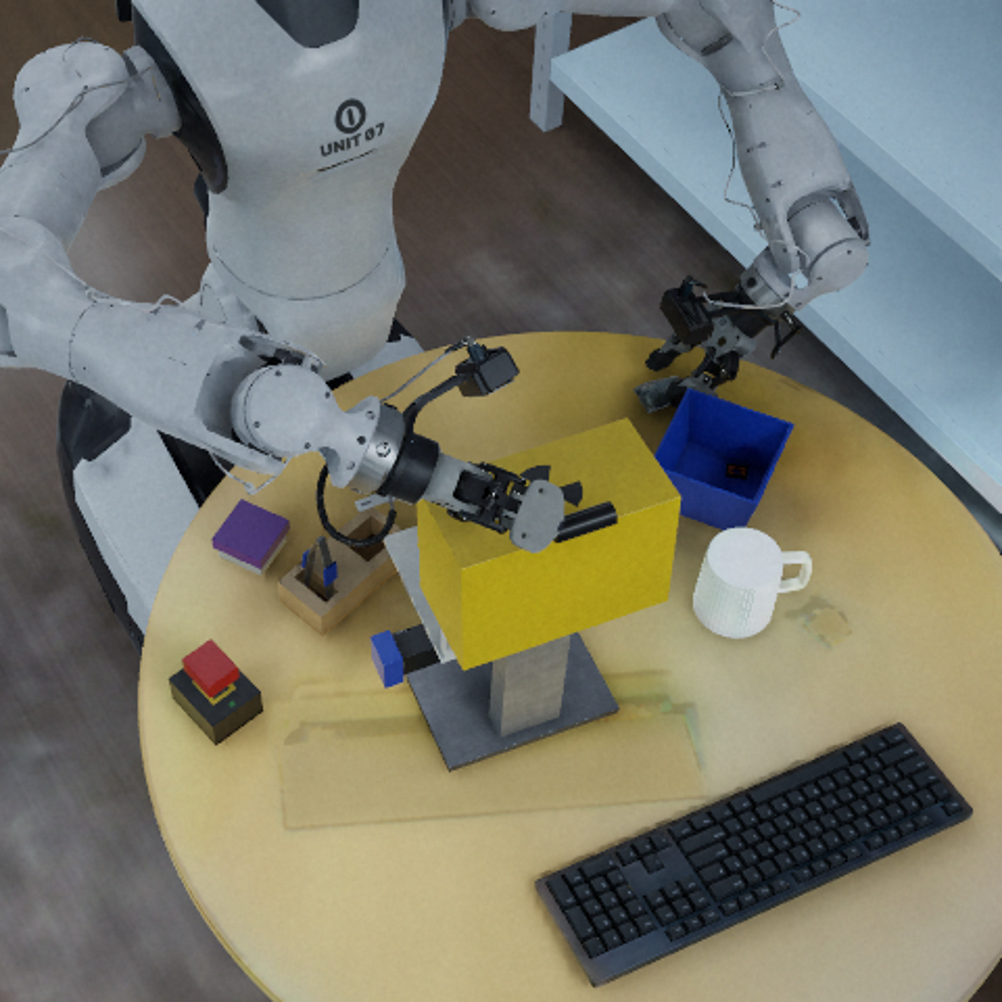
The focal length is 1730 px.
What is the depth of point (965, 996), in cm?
168.4
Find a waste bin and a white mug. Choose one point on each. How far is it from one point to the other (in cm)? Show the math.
Waste bin: at (740, 439), depth ≈ 205.6 cm
White mug: at (748, 598), depth ≈ 187.2 cm
Gap across the image ≈ 18.2 cm
Depth gap = 205.6 - 187.2 = 18.4 cm
Distance = √(gap across the image² + depth gap²) = √(18.2² + 18.4²) = 25.9 cm
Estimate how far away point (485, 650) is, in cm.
159.9
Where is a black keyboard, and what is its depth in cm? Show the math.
Pixel: (859, 790)
Edges: (561, 936), (936, 766)
Apparent span = √((936 - 561)² + (936 - 766)²) = 412 px
Physical span ≈ 44.0 cm
Distance from the camera = focal length × physical span / apparent span = 1730 × 44.0 / 412 = 184.8 cm
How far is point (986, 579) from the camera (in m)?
1.971
